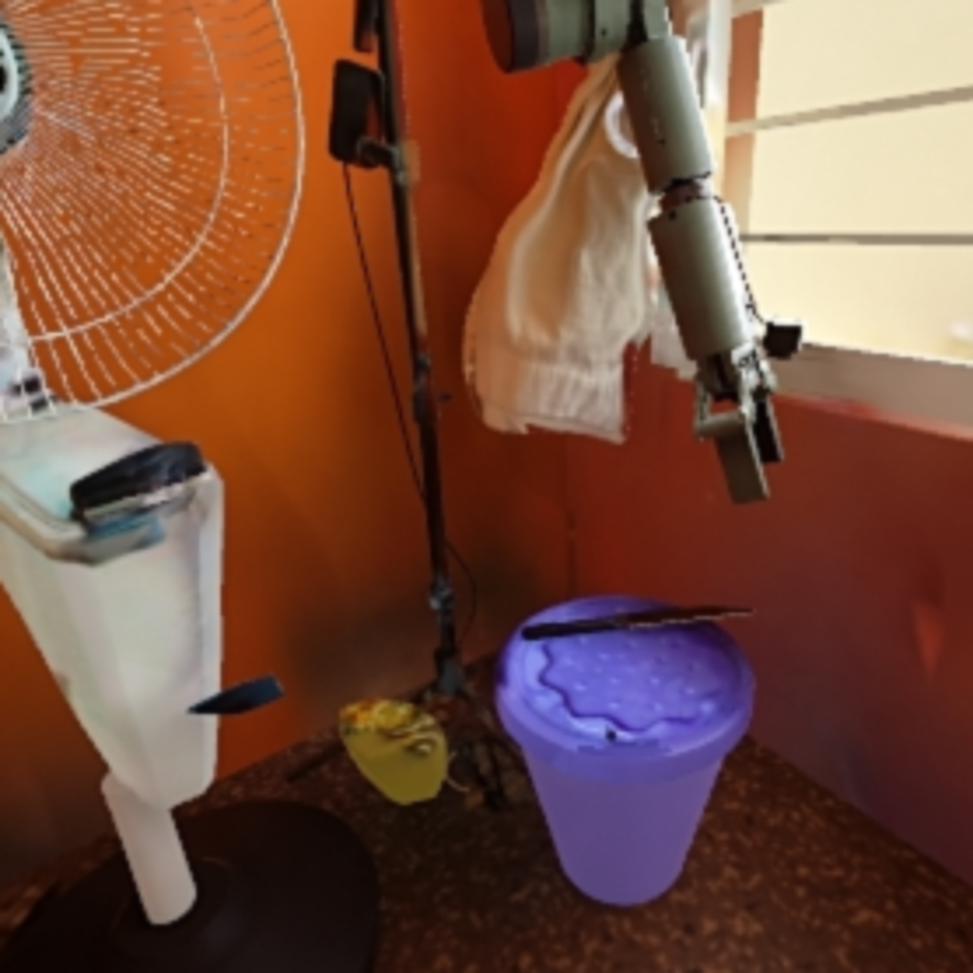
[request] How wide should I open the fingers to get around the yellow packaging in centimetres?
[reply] About 9.6 centimeters.
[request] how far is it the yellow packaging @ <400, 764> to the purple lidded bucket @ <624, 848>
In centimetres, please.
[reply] Just about 23.7 centimeters.
